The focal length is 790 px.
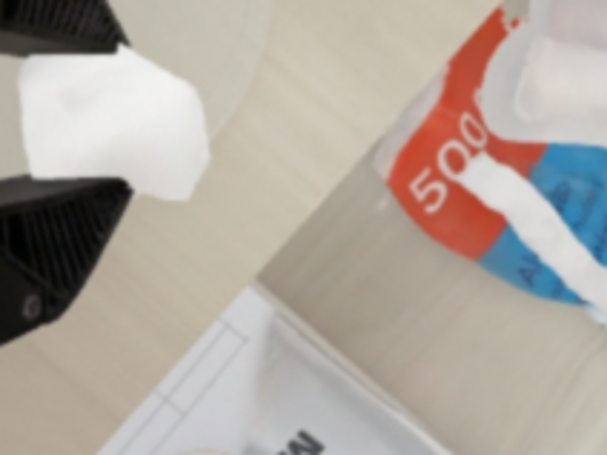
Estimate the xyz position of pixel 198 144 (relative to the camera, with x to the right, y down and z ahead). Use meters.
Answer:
(-0.024, -0.020, 0.189)

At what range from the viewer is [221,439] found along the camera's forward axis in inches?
19.35

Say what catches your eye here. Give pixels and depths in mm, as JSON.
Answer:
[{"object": "white cotton strip", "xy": [559, 250], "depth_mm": 495}]

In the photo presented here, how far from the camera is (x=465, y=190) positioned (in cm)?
51.0

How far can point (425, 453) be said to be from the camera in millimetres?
489

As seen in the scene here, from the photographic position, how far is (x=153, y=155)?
18.4 cm

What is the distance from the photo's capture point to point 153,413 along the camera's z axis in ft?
1.598

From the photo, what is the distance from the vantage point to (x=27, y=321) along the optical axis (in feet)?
0.504

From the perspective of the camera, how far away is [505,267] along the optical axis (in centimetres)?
51.5

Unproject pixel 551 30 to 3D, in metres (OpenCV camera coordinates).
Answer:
(0.157, -0.125, 0.479)

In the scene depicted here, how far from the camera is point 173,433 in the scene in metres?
0.490
